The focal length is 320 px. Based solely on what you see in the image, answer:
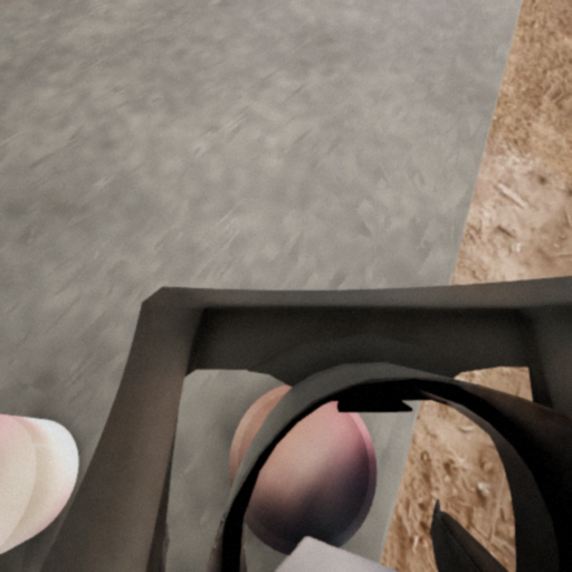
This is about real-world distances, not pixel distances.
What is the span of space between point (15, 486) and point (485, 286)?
16.9cm

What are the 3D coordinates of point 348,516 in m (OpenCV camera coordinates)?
(0.023, 0.086, 0.118)

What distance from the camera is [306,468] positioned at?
0.407ft

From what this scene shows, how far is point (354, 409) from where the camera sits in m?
0.023

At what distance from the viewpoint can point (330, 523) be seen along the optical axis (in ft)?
0.383

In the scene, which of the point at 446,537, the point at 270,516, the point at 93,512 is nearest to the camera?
the point at 93,512

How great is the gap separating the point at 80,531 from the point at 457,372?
0.027 metres

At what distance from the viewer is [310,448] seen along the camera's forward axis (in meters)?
0.127

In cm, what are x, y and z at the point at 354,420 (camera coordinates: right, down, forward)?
(2.8, 5.4, 12.8)

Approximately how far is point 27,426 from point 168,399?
15.3cm

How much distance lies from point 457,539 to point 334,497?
43mm

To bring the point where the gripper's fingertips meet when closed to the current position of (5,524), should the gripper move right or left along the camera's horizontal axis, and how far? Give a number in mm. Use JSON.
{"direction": "left", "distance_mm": 106}

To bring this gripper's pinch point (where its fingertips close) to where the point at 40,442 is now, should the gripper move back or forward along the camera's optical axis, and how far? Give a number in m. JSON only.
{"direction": "forward", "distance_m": 0.024}

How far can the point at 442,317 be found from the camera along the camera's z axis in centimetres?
2.8

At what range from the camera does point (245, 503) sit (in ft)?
0.062

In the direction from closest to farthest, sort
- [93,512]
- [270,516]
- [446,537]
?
[93,512]
[446,537]
[270,516]

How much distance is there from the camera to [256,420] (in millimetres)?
131

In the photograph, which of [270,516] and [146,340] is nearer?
[146,340]

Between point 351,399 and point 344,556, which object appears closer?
point 351,399

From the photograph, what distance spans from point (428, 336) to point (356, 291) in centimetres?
1.3

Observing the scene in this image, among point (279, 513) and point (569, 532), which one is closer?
point (569, 532)

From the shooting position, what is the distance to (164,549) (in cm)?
10.2

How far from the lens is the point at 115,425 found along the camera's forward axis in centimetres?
1.6

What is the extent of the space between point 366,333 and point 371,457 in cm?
11.7

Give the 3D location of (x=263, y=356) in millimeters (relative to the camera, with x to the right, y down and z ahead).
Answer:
(-2, 6, 27)

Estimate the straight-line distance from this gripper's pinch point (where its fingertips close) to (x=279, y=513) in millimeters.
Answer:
16

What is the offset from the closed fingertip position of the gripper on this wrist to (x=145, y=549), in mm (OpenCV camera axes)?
(-15, -61, -81)
